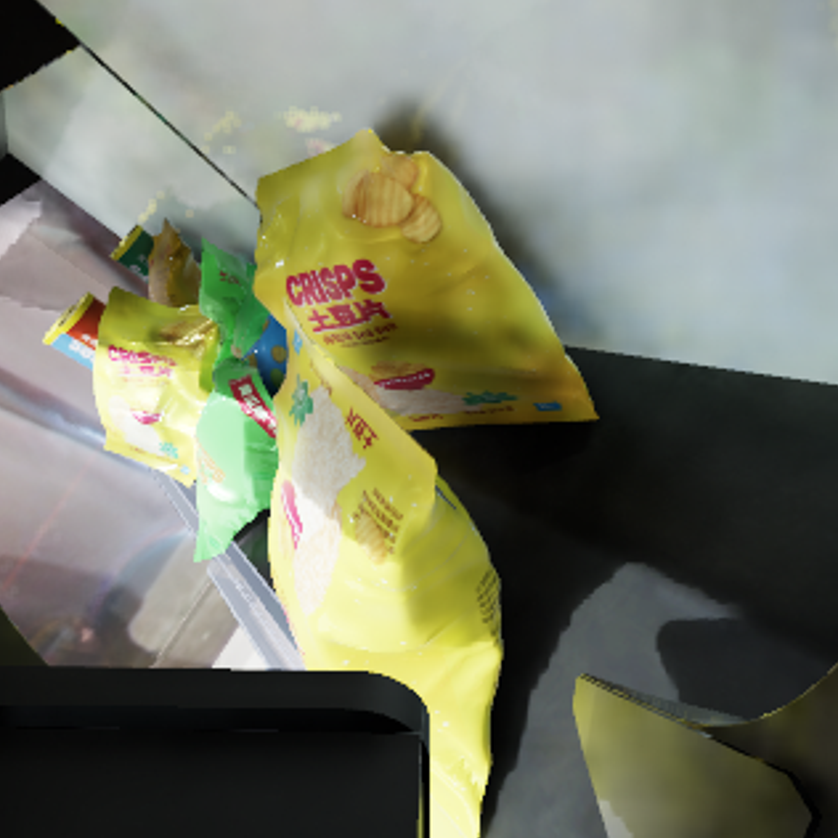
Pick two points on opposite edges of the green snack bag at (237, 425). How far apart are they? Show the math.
Real size ≈ 16.9 cm
Edge pixels: (237, 358), (237, 530)
Apparent size = 530 - 358 = 172 px
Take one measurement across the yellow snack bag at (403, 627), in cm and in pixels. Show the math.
Real size ≈ 26.2 cm
Edge pixels: (286, 333), (479, 817)
Apparent size = √((479 - 286)² + (817 - 333)²) = 521 px
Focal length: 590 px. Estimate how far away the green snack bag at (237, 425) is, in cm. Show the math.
Depth = focal length · real size / apparent size = 590 · 16.9 / 172 = 58.0 cm
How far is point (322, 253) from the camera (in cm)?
34.8
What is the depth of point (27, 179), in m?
1.126
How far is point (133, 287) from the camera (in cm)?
133.2
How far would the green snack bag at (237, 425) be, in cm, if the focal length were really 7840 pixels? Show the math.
Depth = focal length · real size / apparent size = 7840 · 16.9 / 172 = 770.3 cm
